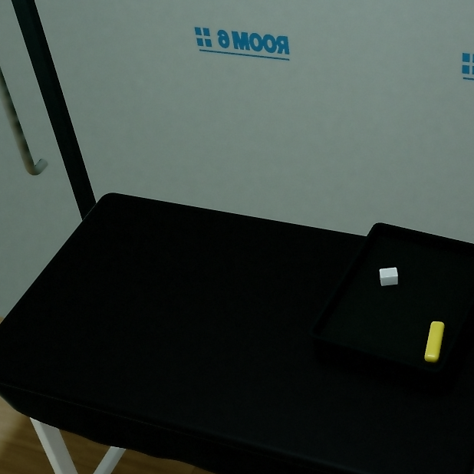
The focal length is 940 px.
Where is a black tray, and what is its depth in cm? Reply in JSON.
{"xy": [393, 336], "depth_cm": 207.3}
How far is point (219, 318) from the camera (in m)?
2.27
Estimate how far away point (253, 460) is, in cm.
201.8
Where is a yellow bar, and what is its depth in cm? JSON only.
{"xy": [434, 338], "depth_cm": 202.5}
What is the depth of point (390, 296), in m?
2.17
